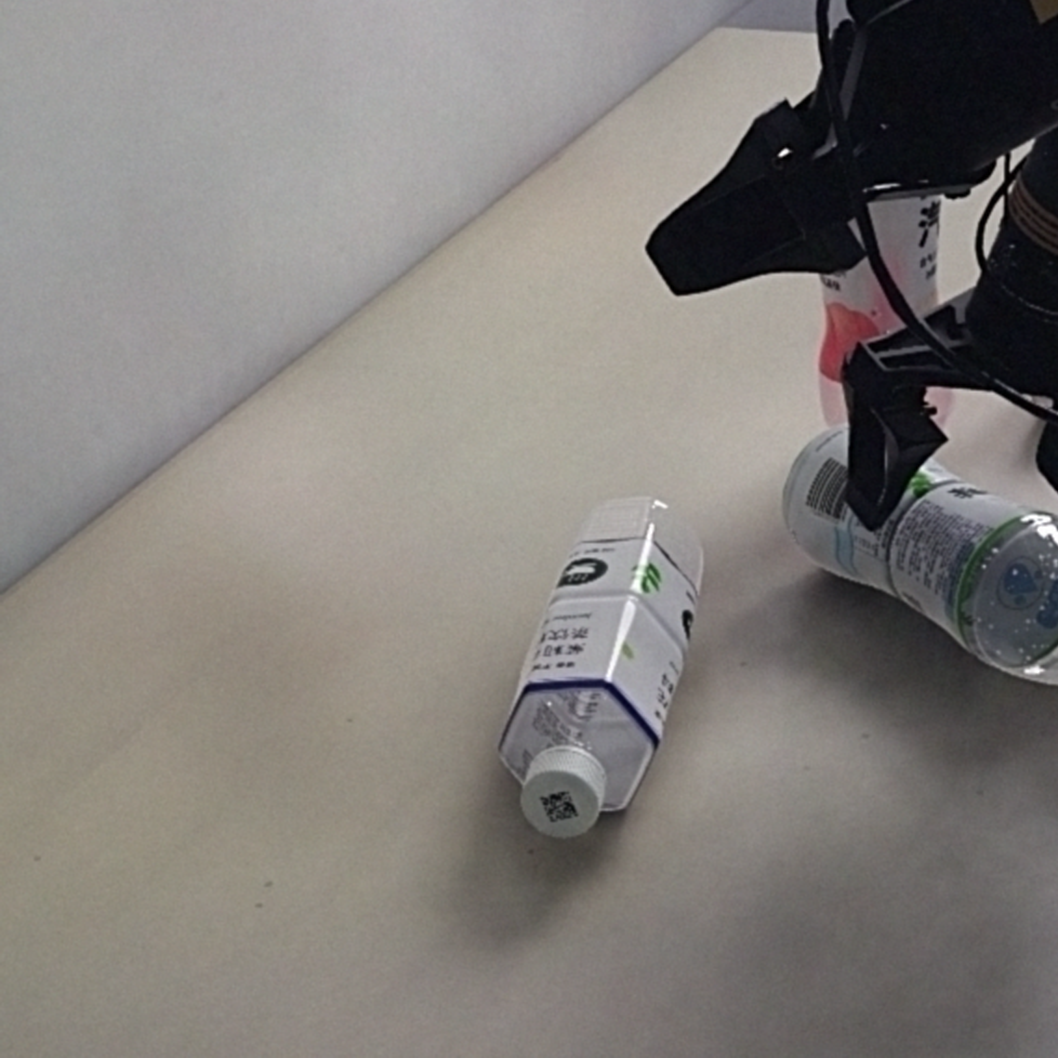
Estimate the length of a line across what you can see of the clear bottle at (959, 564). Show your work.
Real size ≈ 5.8 cm
Edges: (929, 617), (998, 496)
Size in the image = √((998 − 929)² + (617 − 496)²) = 139 px
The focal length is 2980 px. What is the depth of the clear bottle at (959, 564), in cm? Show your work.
Distance from the camera = focal length × real size ÷ size in the image = 2980 × 5.8 ÷ 139 = 124.3 cm
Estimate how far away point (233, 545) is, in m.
1.450
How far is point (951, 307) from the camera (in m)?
1.209
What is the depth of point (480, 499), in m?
1.467
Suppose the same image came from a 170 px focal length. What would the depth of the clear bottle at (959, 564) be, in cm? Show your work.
Distance from the camera = focal length × real size ÷ size in the image = 170 × 5.8 ÷ 139 = 7.1 cm
